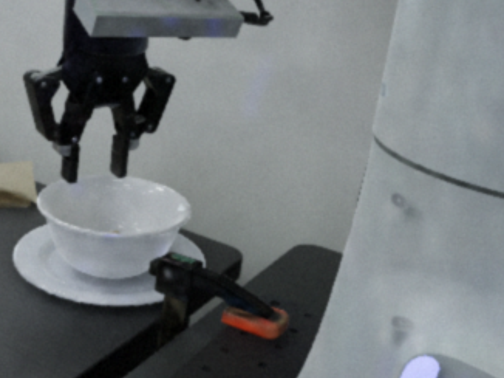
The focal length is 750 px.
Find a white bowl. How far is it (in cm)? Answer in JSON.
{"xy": [122, 208], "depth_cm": 78.2}
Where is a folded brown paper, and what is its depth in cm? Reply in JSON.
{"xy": [19, 178], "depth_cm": 88.6}
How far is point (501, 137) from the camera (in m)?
0.238
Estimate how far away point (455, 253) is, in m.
0.253
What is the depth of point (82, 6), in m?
0.556
